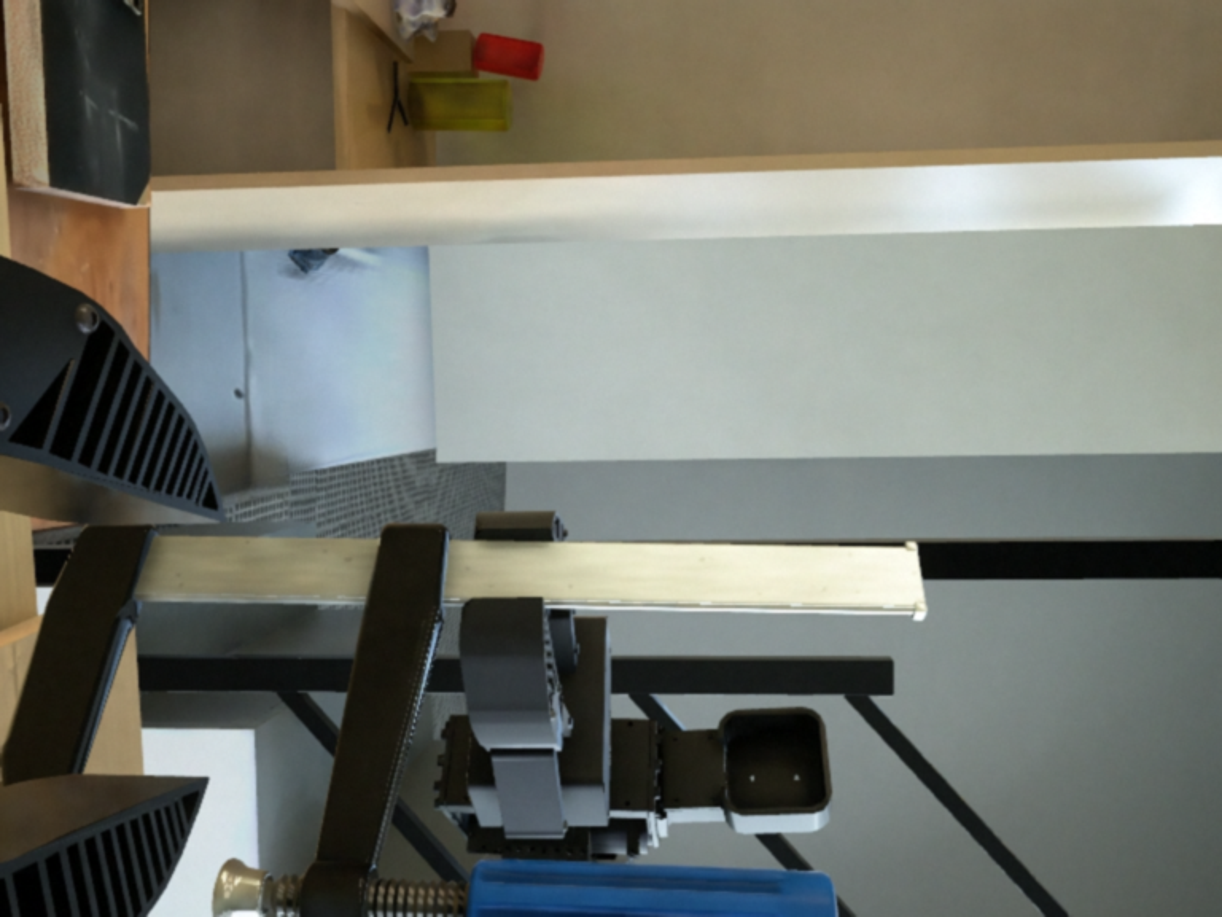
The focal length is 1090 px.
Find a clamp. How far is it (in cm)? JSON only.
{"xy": [61, 664], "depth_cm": 33.7}
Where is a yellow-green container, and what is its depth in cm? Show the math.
Location: (492, 113)
Opposite edges: (407, 103), (513, 106)
Size in pixels = √((513 − 407)² + (106 − 103)²) = 106 px
True size ≈ 15.1 cm
Depth = focal length × true size / size in pixels = 1090 × 15.1 / 106 = 155.3 cm
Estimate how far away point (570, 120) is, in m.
1.689
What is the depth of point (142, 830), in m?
0.151
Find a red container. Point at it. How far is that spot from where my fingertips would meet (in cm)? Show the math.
Where the fingertips would meet: at (144, 646), depth ≈ 17.6 cm
Red container: at (527, 56), depth ≈ 153.1 cm
Ahead = object depth − fingertip depth = 153.1 − 17.6 = 135.5 cm
Right of the fingertips ≈ -4.2 cm
Down from the fingertips ≈ -59.6 cm
Total distance = √(ahead² + right² + down²) = √(135.5² + (-4.2)² + (-59.6)²) = 148.1 cm
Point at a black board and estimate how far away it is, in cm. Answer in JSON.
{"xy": [53, 77], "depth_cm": 53.0}
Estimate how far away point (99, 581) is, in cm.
35.3
